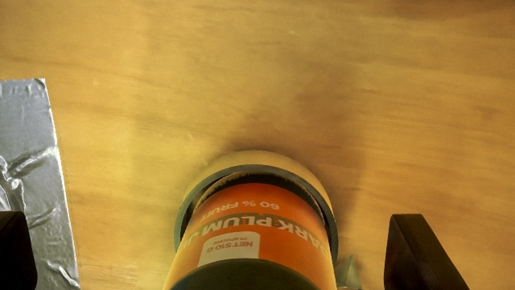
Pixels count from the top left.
Operator: Based on the wrist camera, what up or down move of the end effector aligns it with the surface at 372,223? Answer in a sentence.
Robot: You need 0.08m down.
Operator: what's the forward distance to the tape roll from the fingertips along the tool axis
Tell me briefly.
Robot: Still 0.11m.
Operator: How far is the surface at 417,18 from the end of the gripper fingers? Answer in a sentence.
Robot: The surface at 417,18 is 0.16m away.
Operator: The surface at 40,51 left of the gripper? Yes or no?
Robot: Yes.
Operator: Find the gripper-frame vertical offset from the pointing axis to the surface at 40,51. Answer in a sentence.
Robot: Nudge it 0.01m up.
Operator: What's the sideways correction so the jaws line up with the surface at 372,223? Tell me briefly.
Robot: 0.07m to the right.
Operator: How far to go forward till I'm level with the surface at 40,51? Tell me briefly.
Robot: Around 0.14m to go.
Operator: How far should the end effector advance along its axis to be level with the surface at 372,223? Answer in a sentence.
Robot: The surface at 372,223 is 0.12m ahead.
